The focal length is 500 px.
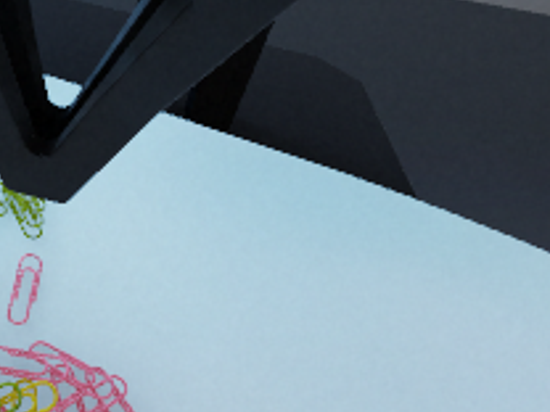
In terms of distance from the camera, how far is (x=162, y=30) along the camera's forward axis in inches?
2.57

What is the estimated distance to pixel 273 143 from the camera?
0.693m

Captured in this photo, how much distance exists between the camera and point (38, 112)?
95mm

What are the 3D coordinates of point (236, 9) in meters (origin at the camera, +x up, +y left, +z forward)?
(0.024, 0.004, 0.062)

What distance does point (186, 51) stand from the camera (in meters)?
0.068

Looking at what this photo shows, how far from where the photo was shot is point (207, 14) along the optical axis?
0.203ft

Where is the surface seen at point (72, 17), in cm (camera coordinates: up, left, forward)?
(31.8, 32.4, 76.4)

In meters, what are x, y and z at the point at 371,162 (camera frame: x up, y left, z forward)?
(0.064, -0.103, 0.744)

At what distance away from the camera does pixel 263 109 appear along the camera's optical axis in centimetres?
75.0

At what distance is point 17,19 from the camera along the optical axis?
3.23 inches

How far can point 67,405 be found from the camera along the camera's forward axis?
0.139m

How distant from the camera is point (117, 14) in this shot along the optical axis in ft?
2.714
